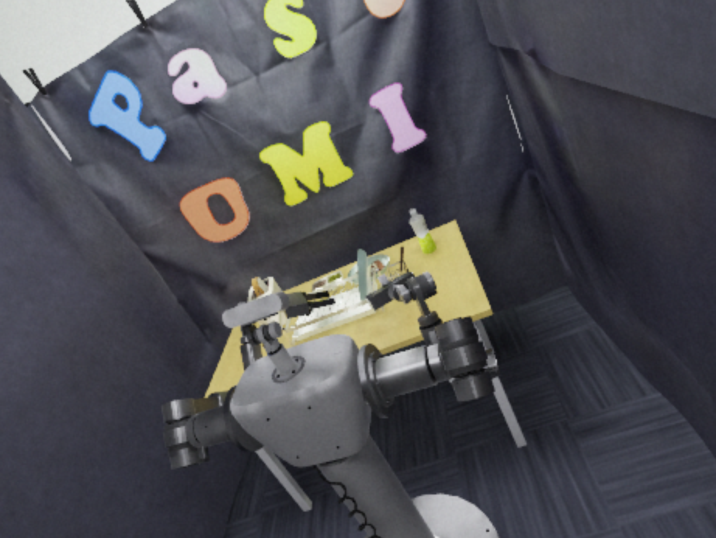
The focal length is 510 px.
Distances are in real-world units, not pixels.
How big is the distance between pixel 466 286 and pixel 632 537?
981mm

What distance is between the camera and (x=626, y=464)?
1801 millimetres

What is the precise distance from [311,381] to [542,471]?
4.228ft

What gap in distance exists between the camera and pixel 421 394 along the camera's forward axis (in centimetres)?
260.2

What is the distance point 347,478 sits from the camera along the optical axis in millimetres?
1243

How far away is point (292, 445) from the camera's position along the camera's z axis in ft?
3.85

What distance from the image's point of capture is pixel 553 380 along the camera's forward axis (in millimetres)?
2290

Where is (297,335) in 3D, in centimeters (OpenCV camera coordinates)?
(-25.0, 31.4, 211.7)

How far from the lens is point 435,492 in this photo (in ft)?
6.74

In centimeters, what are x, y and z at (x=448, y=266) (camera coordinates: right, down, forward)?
(37.1, 2.6, 206.0)

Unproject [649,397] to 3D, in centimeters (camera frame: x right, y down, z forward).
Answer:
(117.7, 54.8, 199.5)

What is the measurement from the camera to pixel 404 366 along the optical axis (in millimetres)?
1113

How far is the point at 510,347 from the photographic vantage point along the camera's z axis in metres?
2.61

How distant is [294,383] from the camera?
112.8 cm
